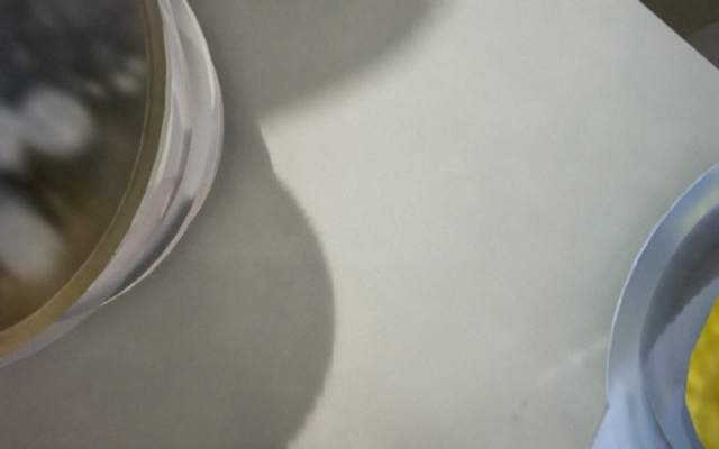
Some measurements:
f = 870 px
the surface at (202, 181) vs the surface at (44, 228) closest: The surface at (44, 228)
depth at the surface at (643, 340): 22 cm
the surface at (671, 264) depth: 22 cm
true distance the surface at (2, 89) to the surface at (127, 135): 2 cm
